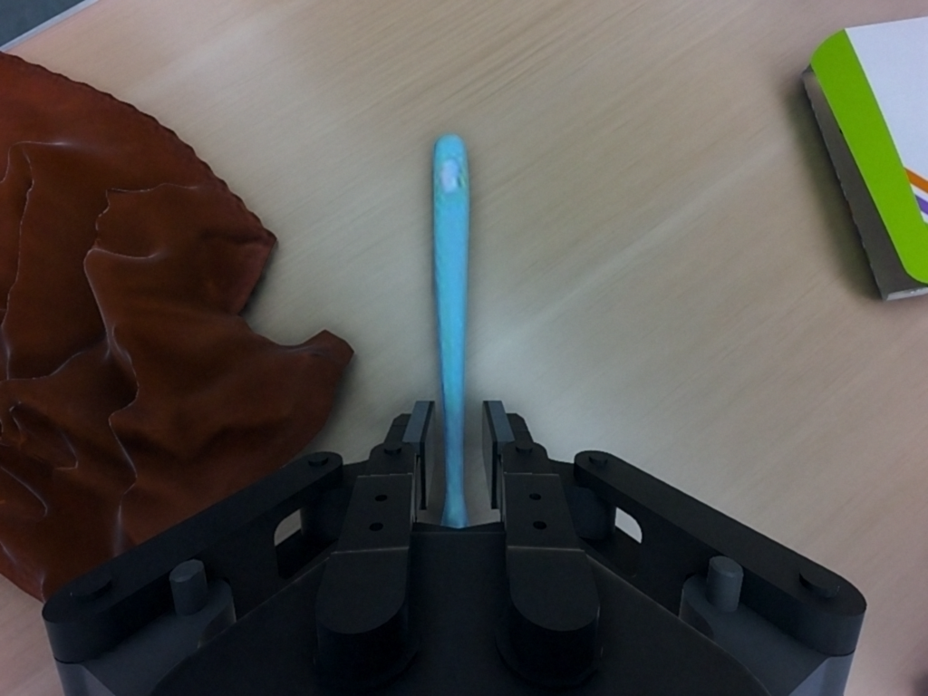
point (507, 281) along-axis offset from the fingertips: 36 mm
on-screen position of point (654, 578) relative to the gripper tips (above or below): below
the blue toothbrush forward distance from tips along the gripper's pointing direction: 27 mm
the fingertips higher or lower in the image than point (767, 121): lower
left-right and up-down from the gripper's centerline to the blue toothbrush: left by 4 mm, up by 58 mm
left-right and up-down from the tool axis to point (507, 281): right by 20 mm, up by 51 mm
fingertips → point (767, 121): 195 mm
